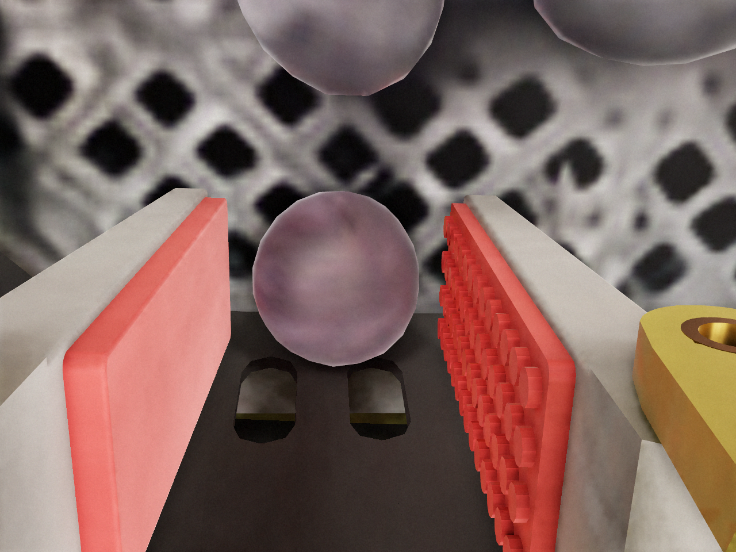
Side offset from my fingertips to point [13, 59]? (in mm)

Close to 47 millimeters to the left.

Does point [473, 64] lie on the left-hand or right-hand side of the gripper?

Hmm, right.

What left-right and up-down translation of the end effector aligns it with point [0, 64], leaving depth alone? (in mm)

49 millimeters to the left and 29 millimeters up should do it.

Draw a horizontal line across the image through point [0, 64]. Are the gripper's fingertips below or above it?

The gripper's fingertips appear below point [0, 64] in the image.

